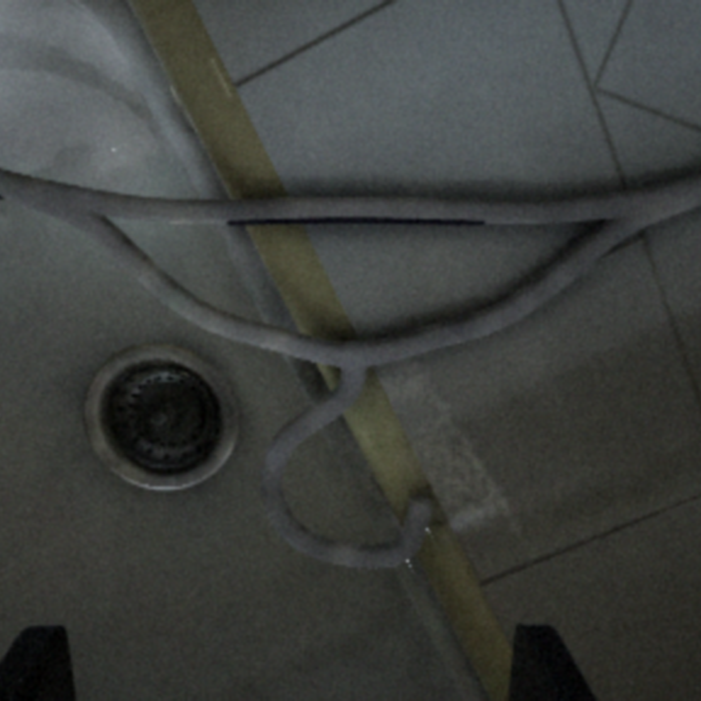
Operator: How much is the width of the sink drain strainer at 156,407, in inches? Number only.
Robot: 3.2
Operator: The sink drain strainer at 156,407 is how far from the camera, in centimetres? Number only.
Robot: 43.5
